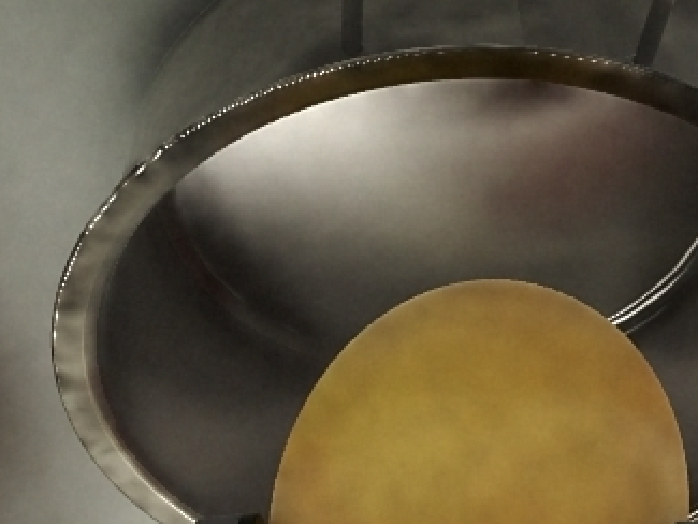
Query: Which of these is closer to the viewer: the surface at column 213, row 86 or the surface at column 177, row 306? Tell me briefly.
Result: Should be the surface at column 213, row 86.
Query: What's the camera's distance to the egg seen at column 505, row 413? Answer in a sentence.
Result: I'd say 136 mm.
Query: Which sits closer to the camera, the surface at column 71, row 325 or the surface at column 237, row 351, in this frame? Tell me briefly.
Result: Looks like the surface at column 71, row 325.
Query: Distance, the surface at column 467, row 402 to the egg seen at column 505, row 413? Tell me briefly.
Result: Around 4 mm.
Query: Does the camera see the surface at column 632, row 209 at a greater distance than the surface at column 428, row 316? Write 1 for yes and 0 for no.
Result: 1
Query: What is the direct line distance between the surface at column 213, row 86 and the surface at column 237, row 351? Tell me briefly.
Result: roughly 66 mm
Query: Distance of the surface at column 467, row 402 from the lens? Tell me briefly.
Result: Somewhere near 137 mm.
